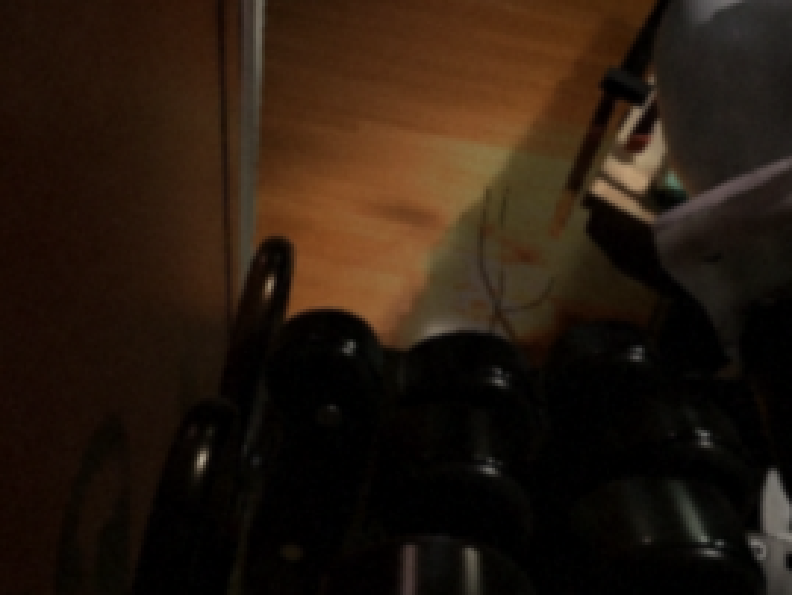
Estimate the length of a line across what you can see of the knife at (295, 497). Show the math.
True size ≈ 2.0 cm
Endpoints: (259, 492), (356, 507)
Apparent size = √((356 − 259)² + (507 − 492)²) = 98 px
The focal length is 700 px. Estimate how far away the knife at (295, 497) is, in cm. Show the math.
Distance = focal length × true size ÷ apparent size = 700 × 2.0 ÷ 98 = 14.3 cm
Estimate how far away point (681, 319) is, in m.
1.407
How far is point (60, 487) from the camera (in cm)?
16.1
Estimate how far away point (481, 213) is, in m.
1.749
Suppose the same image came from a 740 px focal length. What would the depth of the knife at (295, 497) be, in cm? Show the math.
Distance = focal length × true size ÷ apparent size = 740 × 2.0 ÷ 98 = 15.1 cm
